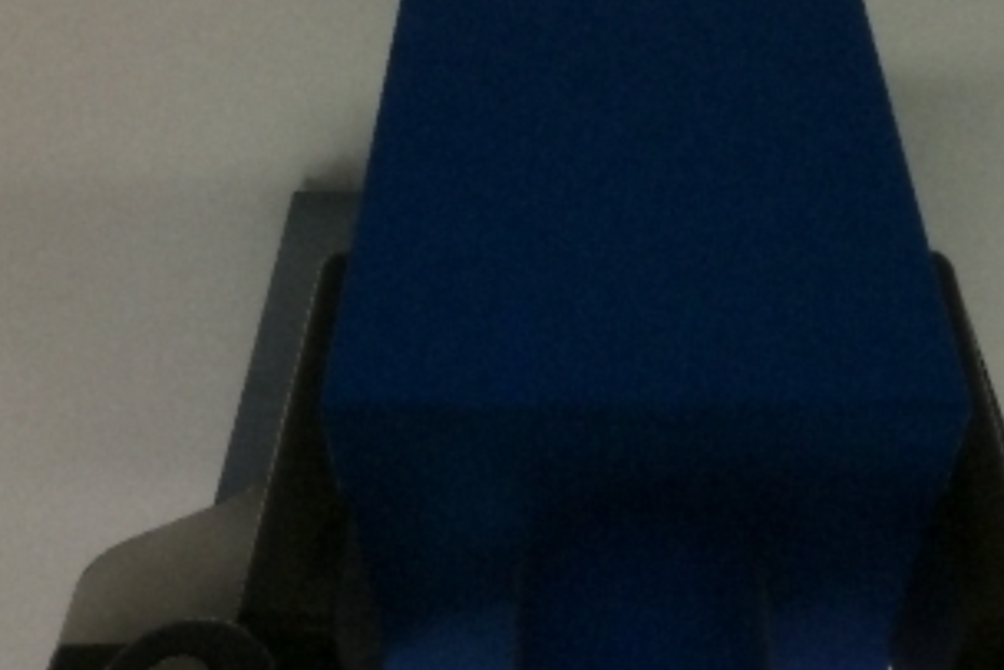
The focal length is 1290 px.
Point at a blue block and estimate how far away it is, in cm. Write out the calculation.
Pixel: (642, 321)
Edge pixels: (324, 384), (966, 384)
Apparent span = 966 - 324 = 642 px
Real span ≈ 4.4 cm
Distance = focal length · real span / apparent span = 1290 · 4.4 / 642 = 8.8 cm
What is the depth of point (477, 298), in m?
0.094
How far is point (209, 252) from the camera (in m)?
0.250
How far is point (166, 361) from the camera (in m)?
0.272
